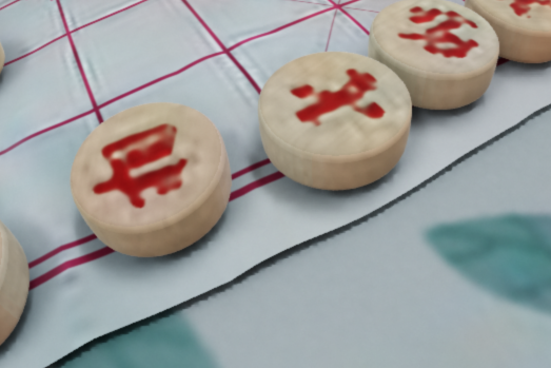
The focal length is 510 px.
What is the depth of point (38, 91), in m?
0.096
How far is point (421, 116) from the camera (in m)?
0.093
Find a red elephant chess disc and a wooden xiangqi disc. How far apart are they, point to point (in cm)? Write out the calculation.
Red elephant chess disc: pixel (138, 160), depth ≈ 7.1 cm
Wooden xiangqi disc: pixel (347, 129), depth ≈ 7.6 cm
Gap across the image ≈ 3.1 cm
Depth gap = 7.6 - 7.1 = 0.5 cm
Straight-line distance = √(gap across the image² + depth gap²) = √(3.1² + 0.5²) = 3.1 cm
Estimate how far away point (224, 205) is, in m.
0.075
